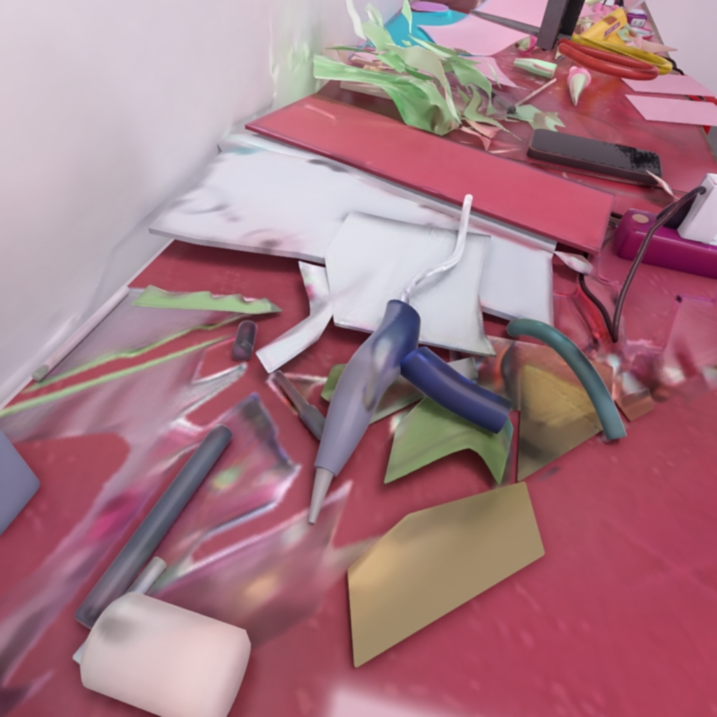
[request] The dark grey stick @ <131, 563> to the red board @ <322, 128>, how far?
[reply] 508 mm.
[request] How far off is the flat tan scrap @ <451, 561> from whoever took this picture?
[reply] 279 mm.
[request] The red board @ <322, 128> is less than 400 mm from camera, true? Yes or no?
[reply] No.
